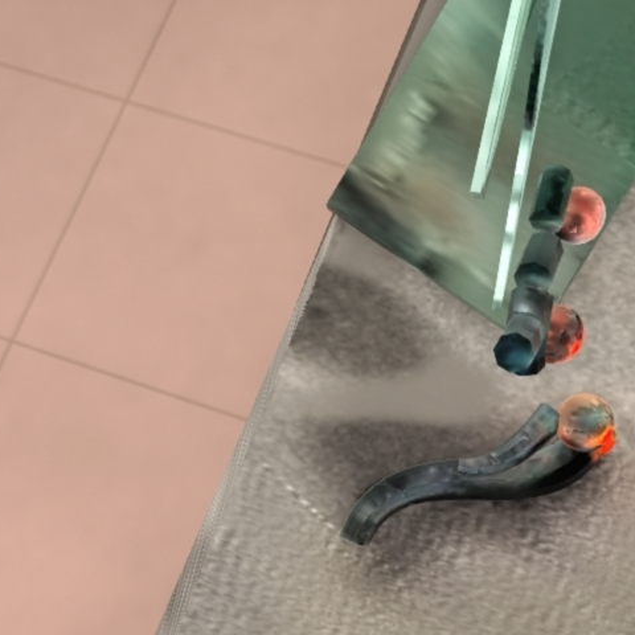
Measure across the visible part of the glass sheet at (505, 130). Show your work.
Physical span ~ 15.9 cm
Edges: (399, 80), (629, 189)
Span in the image = sqrt((629 - 399)**2 + (189 - 80)**2) = 255 px
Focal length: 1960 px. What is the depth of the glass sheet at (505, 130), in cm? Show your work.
Depth = focal length * physical span / span in the image = 1960 * 15.9 / 255 = 122.2 cm
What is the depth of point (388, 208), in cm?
118.0
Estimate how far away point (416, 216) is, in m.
1.176
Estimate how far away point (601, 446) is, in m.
1.097
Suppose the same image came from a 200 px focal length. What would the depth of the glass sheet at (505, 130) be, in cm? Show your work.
Depth = focal length * physical span / span in the image = 200 * 15.9 / 255 = 12.5 cm
